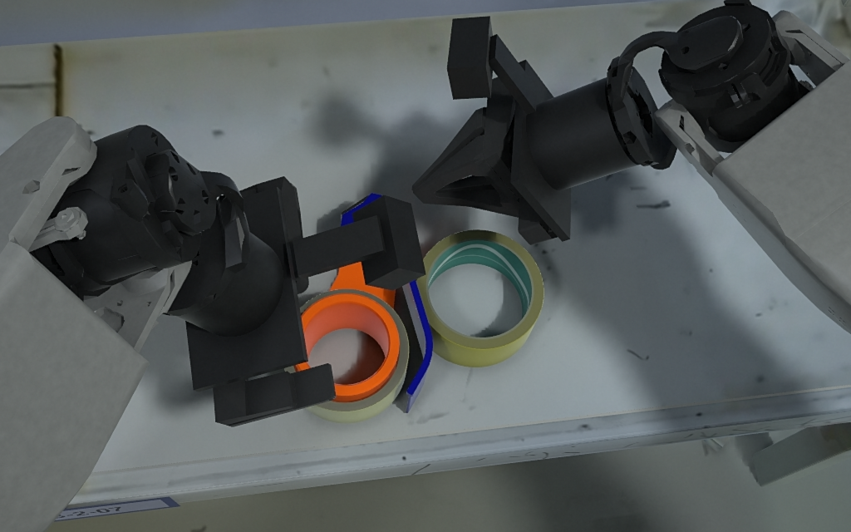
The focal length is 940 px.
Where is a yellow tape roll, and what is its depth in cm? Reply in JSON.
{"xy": [510, 342], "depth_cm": 67.4}
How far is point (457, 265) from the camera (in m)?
0.744
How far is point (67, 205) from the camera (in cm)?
38.2
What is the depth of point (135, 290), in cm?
42.8
